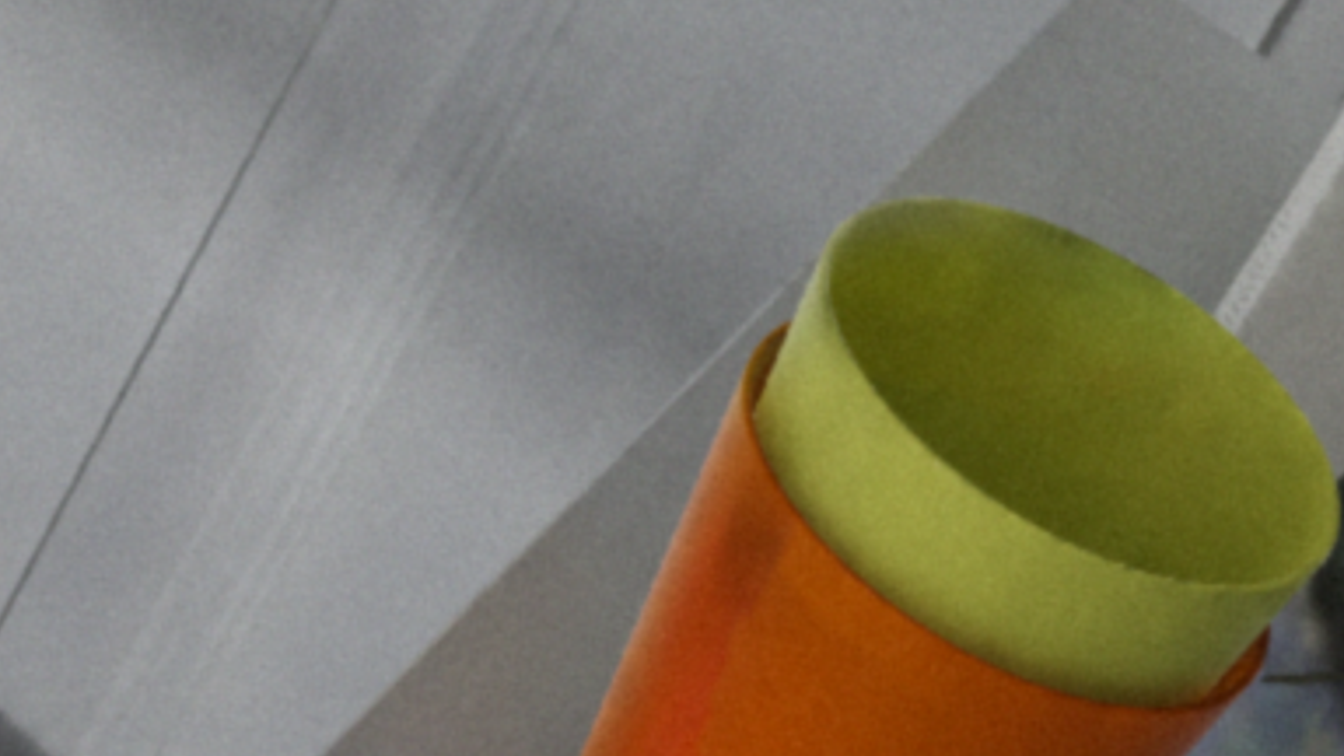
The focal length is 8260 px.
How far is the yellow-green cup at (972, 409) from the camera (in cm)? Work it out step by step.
Real span ~ 7.3 cm
Endpoints: (798, 305), (1290, 601)
Span in the image = sqrt((1290 - 798)**2 + (601 - 305)**2) = 574 px
Distance = focal length * real span / span in the image = 8260 * 7.3 / 574 = 105.0 cm
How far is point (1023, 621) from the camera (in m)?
1.042
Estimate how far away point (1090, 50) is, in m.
1.388
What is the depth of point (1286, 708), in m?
1.121
